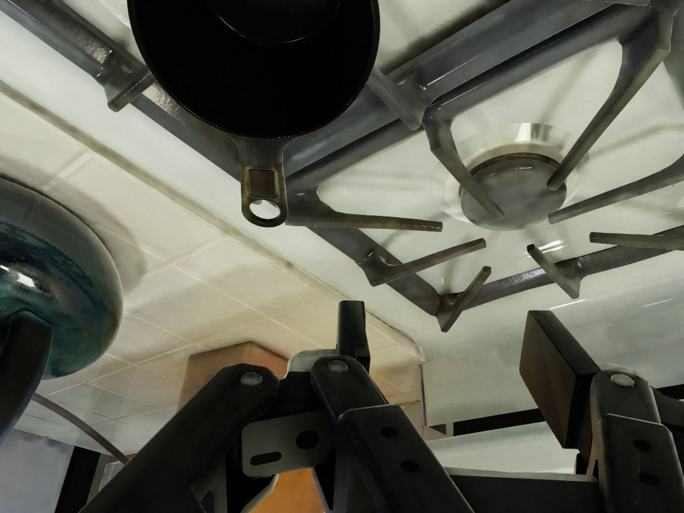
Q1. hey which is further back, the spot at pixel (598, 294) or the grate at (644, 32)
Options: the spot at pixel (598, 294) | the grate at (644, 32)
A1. the spot at pixel (598, 294)

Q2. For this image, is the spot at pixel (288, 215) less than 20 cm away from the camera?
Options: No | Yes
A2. No

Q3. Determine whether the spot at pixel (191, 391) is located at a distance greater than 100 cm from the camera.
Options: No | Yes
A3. No

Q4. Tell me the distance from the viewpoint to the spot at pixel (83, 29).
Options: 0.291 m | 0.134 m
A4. 0.291 m

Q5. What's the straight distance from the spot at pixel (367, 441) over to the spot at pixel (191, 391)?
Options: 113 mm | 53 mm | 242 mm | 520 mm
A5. 520 mm

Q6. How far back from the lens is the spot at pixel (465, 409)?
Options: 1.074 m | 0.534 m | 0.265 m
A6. 0.534 m

